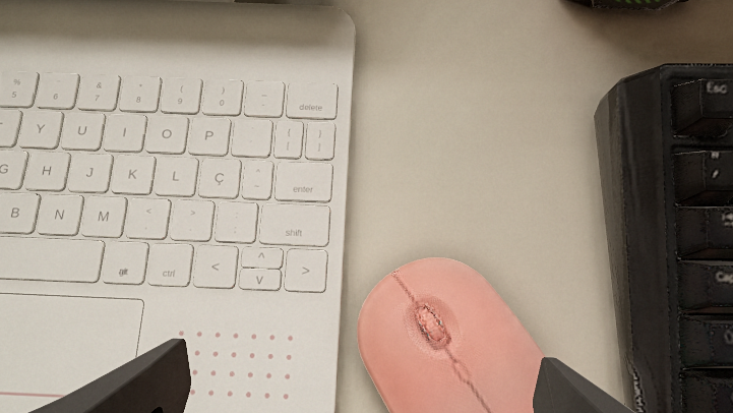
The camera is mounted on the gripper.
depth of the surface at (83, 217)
20.4 centimetres
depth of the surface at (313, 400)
18.7 centimetres
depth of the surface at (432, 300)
18.4 centimetres
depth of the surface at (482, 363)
17.4 centimetres
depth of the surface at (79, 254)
19.9 centimetres
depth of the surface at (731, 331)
16.4 centimetres
